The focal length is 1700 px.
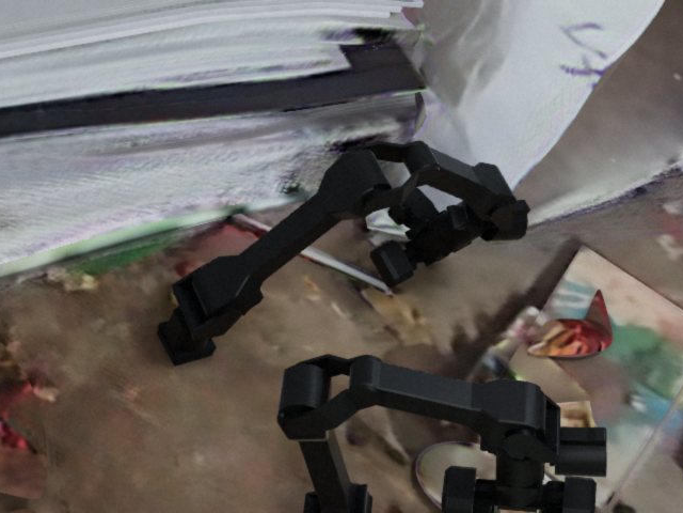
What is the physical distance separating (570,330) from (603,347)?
0.200 feet

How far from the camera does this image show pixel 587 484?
208.0 cm

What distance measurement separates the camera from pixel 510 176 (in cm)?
264.4

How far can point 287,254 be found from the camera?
2.286 meters

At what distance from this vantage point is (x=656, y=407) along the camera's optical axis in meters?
2.627

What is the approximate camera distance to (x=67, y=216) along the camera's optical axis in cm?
236.4

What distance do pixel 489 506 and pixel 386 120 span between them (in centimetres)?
72.2

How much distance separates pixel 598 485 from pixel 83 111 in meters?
0.925

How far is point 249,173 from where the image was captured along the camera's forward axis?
8.238 ft

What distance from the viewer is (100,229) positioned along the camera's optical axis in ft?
7.946

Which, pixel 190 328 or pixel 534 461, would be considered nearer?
pixel 534 461

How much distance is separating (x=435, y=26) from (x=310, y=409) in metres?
0.833

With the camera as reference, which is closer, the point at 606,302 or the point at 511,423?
the point at 511,423

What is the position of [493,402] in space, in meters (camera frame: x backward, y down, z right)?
(-1.943, 0.167, 0.174)

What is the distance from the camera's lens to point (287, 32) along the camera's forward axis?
2.368 meters

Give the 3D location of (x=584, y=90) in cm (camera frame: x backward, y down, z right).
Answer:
(-256.3, -25.0, 36.6)

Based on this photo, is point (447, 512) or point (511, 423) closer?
point (511, 423)

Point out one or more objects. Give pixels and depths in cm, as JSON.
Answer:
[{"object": "red leaf-shaped scrap", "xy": [596, 338], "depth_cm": 263.3}, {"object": "thin stick", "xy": [352, 273], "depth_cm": 259.6}]
